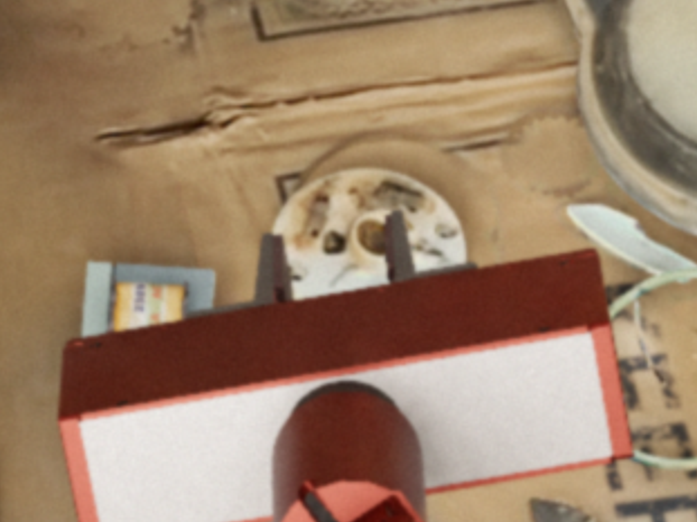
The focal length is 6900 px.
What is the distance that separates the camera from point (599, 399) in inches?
78.79

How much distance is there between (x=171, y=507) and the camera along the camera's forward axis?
2009 millimetres

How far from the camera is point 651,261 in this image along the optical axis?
7.856 feet

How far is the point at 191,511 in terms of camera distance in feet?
6.594

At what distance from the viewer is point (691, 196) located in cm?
235.5

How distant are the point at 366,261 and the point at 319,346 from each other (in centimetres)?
35.5

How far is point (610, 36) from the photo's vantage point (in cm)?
237.6

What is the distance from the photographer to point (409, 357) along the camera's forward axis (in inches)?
78.60

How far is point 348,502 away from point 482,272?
0.566ft

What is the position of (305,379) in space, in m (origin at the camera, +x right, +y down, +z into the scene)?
(-0.012, 0.034, 1.998)

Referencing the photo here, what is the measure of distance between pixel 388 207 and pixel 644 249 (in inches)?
3.54

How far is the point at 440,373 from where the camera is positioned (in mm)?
1998

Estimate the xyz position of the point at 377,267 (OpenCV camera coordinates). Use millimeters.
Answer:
(10, 2, 2376)

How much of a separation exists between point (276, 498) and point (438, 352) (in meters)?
0.088

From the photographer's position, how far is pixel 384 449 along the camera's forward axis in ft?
6.350

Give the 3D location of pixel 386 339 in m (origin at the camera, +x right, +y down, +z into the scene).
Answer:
(0.011, 0.023, 2.016)
